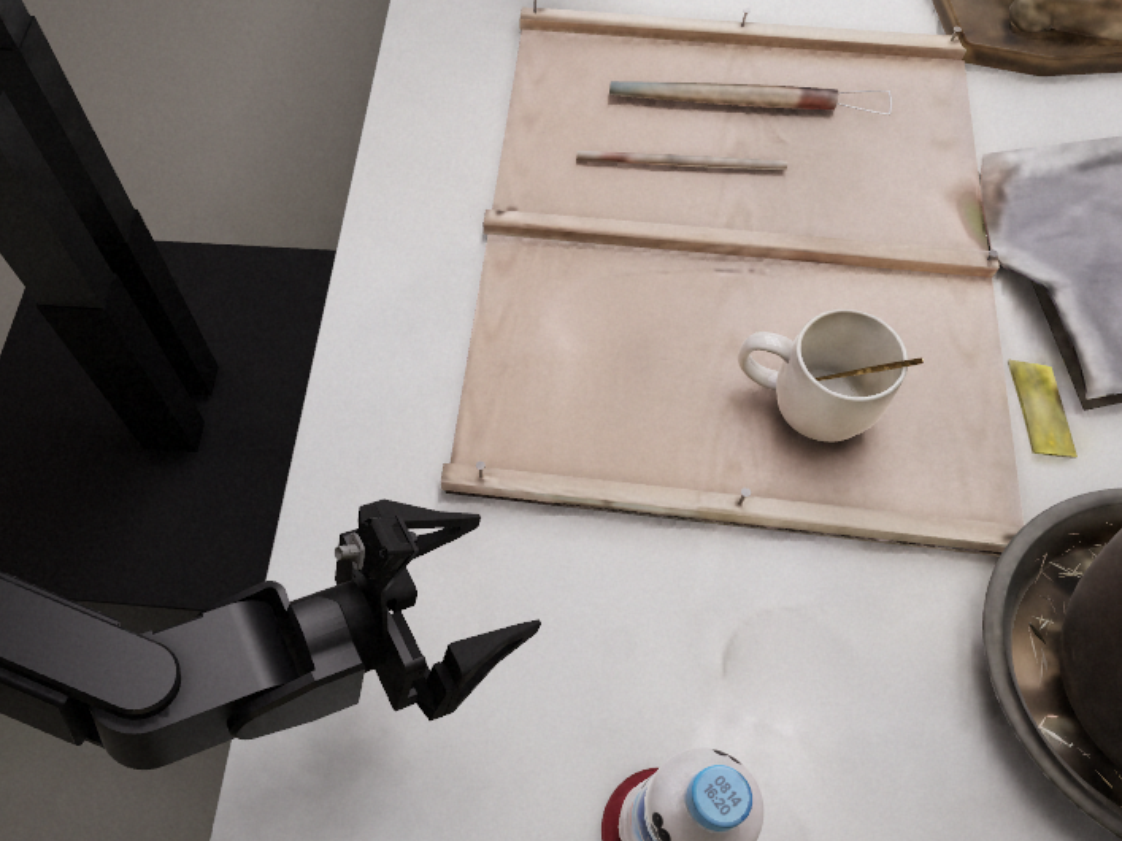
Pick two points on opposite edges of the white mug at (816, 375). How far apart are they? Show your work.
Real span ≈ 10.3 cm
Edges: (779, 408), (881, 318)
Apparent span = √((881 - 779)² + (408 - 318)²) = 136 px
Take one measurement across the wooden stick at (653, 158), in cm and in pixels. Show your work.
Real span ≈ 20.2 cm
Edges: (576, 155), (786, 165)
Apparent span = √((786 - 576)² + (165 - 155)²) = 210 px
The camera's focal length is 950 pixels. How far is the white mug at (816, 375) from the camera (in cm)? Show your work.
Depth = focal length × real span / apparent span = 950 × 10.3 / 136 = 71.9 cm
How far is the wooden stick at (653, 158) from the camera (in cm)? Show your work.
Depth = focal length × real span / apparent span = 950 × 20.2 / 210 = 91.4 cm
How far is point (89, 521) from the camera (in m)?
1.324
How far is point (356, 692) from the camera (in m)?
0.574
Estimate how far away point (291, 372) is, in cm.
142.0
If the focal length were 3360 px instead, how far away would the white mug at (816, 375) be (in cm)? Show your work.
Depth = focal length × real span / apparent span = 3360 × 10.3 / 136 = 254.5 cm
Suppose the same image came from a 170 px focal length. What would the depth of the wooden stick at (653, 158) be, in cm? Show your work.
Depth = focal length × real span / apparent span = 170 × 20.2 / 210 = 16.4 cm
